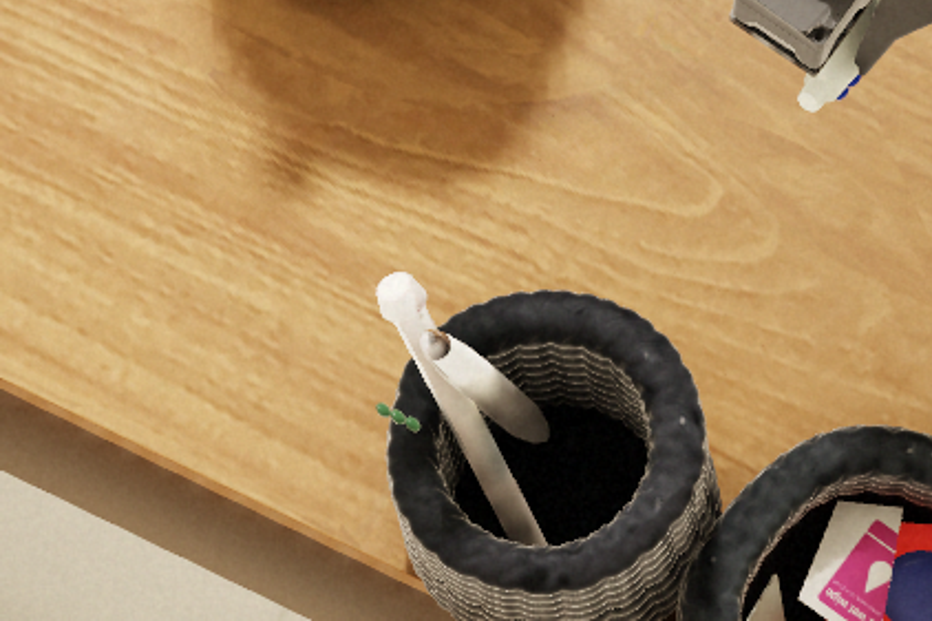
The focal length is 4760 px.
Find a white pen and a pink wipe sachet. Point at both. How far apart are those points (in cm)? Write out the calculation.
White pen: at (451, 352), depth ≈ 122.9 cm
Pink wipe sachet: at (864, 560), depth ≈ 131.7 cm
Difference across the image ≈ 12.4 cm
Depth difference = 131.7 − 122.9 = 8.8 cm
Distance = √(difference across the image² + depth difference²) = √(12.4² + 8.8²) = 15.2 cm
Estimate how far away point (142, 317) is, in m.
1.36
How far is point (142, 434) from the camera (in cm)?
135.4
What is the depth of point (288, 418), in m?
1.36
